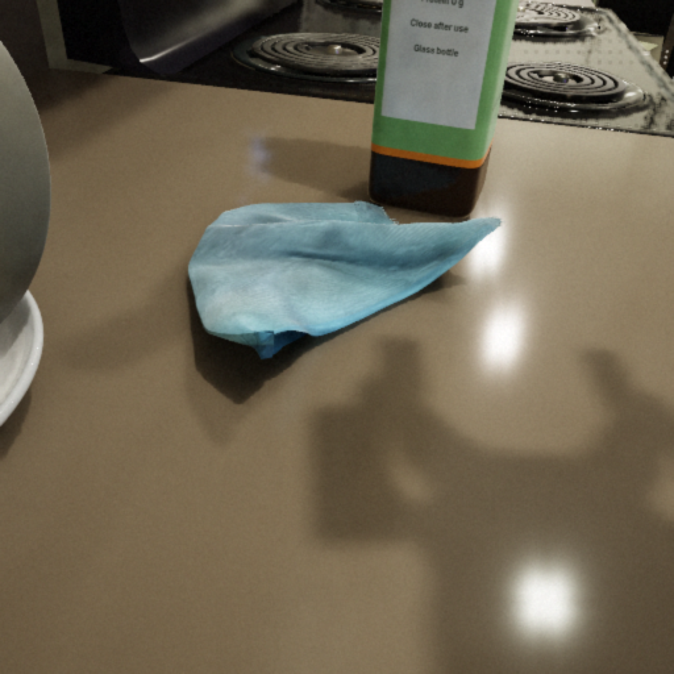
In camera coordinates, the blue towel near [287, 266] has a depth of 36.0 centimetres.
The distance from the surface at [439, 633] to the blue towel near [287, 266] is 21.1 centimetres.
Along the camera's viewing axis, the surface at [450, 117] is 40.3 centimetres out.
